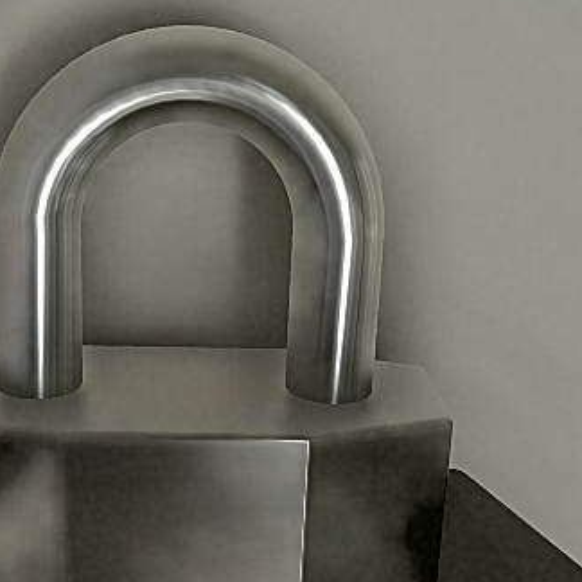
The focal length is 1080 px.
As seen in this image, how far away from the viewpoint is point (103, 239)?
0.405 feet

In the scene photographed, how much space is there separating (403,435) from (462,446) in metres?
0.03

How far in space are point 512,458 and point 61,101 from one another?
0.07 metres

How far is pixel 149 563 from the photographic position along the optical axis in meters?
0.10

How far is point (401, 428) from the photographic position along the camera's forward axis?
0.346 ft

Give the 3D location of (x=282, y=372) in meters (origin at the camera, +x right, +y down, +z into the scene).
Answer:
(-0.001, 0.009, 0.117)

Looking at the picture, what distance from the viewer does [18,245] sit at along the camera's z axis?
0.333 feet

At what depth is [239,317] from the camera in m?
0.13

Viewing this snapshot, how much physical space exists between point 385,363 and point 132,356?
0.03 meters

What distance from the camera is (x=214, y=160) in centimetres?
12.2

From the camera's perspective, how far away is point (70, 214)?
103 millimetres

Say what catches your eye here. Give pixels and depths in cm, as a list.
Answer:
- silver padlock (189, 520): 10.3 cm

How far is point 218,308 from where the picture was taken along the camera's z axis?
12.8 cm

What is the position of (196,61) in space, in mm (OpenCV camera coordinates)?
(-9, -21, 98)

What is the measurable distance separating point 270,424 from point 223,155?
0.111ft
